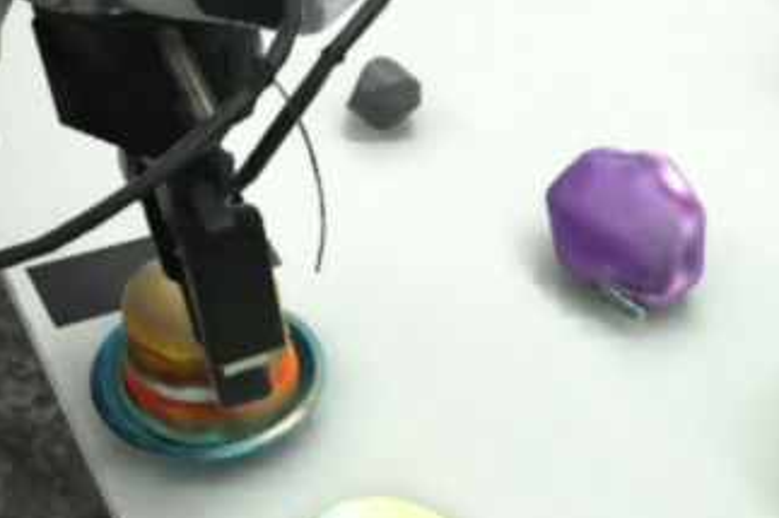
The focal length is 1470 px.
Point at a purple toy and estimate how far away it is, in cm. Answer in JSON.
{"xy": [604, 230], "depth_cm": 66.7}
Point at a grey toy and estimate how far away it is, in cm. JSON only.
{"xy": [375, 99], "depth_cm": 76.0}
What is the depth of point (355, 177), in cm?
75.1
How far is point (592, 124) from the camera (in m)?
0.809
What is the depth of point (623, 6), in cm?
91.3
